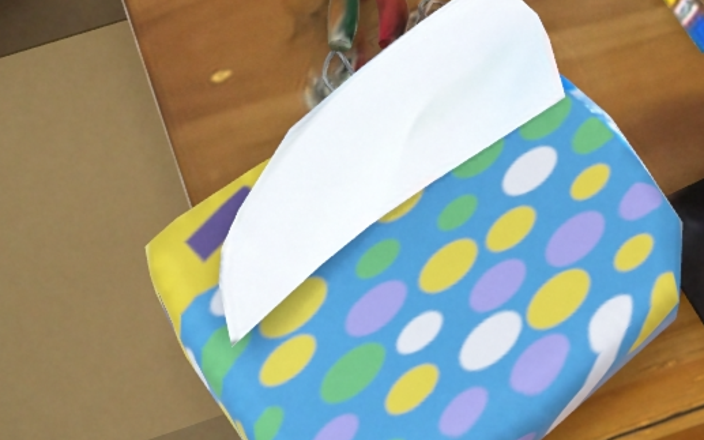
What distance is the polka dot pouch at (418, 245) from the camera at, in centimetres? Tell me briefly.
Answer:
It's roughly 69.4 centimeters from the lens.
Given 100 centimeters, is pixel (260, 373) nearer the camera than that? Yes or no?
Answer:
Yes
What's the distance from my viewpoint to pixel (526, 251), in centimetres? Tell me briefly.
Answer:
It's roughly 69.0 centimeters from the lens.
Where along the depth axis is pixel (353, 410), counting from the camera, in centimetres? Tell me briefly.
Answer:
Depth: 66.1 centimeters.
